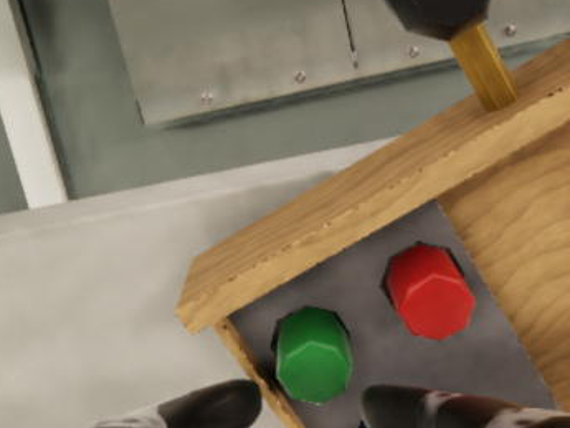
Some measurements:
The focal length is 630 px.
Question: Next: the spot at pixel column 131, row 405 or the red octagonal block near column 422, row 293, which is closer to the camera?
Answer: red octagonal block near column 422, row 293

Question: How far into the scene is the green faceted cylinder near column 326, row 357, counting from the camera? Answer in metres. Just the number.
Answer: 0.163

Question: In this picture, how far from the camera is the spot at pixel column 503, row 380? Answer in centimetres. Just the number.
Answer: 18.3

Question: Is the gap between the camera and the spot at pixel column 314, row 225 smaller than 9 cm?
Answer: No

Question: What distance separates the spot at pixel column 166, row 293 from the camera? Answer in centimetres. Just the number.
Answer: 19.7

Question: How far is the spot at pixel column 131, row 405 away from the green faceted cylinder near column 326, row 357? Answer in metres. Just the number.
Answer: 0.081

